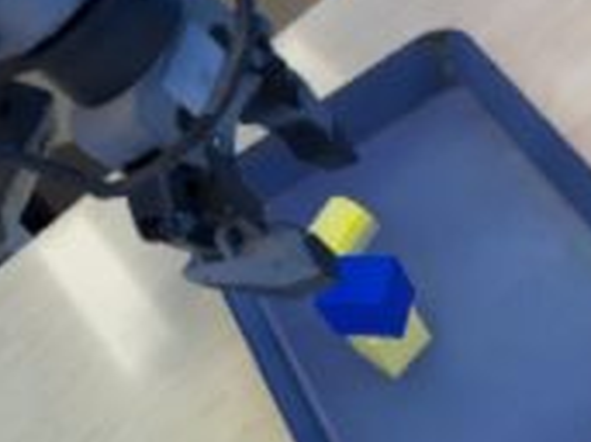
Tell me how far into the scene the point at column 492, row 188 sits, measured from the camera.
A: 16.5 centimeters
B: 31.2 centimeters
C: 58.9 centimeters
C: 58.9 centimeters
distance from the point at column 492, row 188 to the dark blue cube located at column 364, row 281?
A: 19.2 centimeters
B: 12.0 centimeters
C: 30.7 centimeters
B: 12.0 centimeters
What distance separates the dark blue cube located at column 364, row 281 from the camera?
A: 23.7 centimeters
B: 108.3 centimeters
C: 11.1 centimeters
D: 50.7 centimeters
D: 50.7 centimeters
